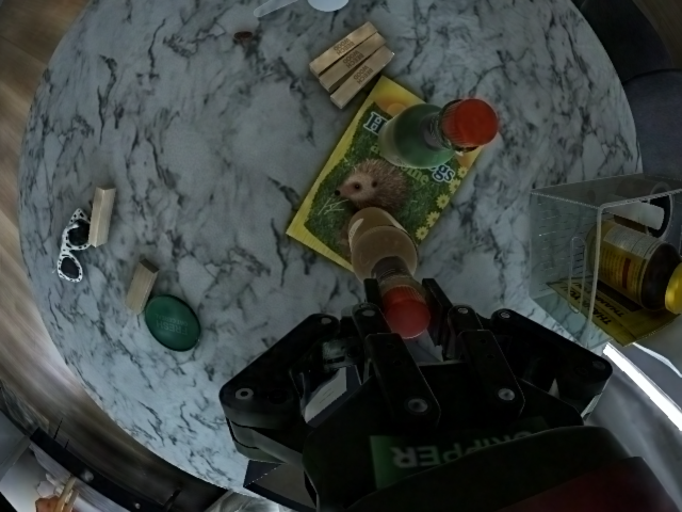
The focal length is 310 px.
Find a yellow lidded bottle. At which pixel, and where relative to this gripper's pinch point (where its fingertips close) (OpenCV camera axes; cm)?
(649, 272), offset (29.1, -0.4, 3.8)

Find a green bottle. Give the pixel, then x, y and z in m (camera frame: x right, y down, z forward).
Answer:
[421,122], at (0.050, -0.083, 0.176)

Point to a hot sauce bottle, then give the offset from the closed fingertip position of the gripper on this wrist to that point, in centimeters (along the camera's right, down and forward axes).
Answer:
(372,252), offset (-1.1, -2.4, 3.3)

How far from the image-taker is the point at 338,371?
0.12 metres

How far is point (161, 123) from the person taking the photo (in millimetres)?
286

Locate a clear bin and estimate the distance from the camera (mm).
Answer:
[570,216], 237 mm

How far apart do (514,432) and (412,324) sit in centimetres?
8.0

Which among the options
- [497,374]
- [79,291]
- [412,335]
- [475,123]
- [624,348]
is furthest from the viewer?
[624,348]

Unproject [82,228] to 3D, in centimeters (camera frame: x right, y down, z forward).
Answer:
(-34.6, -3.6, 31.2)

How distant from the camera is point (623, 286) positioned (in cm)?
25.1

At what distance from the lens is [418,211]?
0.31 m

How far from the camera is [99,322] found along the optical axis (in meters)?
0.37

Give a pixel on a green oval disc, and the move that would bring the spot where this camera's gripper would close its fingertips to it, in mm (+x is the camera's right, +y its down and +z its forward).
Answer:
(174, 325), offset (-250, 70, 188)

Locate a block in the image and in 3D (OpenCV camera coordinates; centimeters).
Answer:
(327,78), at (-1.2, -16.5, 25.6)

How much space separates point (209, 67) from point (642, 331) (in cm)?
53.5

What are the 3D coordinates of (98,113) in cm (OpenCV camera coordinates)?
(-30.6, -17.9, 27.6)

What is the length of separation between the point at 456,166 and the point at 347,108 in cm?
12.7

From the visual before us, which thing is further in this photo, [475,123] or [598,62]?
[598,62]

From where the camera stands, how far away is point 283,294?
13.75 inches

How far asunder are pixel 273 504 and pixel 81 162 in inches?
58.84

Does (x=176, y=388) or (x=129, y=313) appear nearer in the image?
(x=129, y=313)

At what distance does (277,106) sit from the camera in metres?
0.29

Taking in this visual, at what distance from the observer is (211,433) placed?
42.9 cm
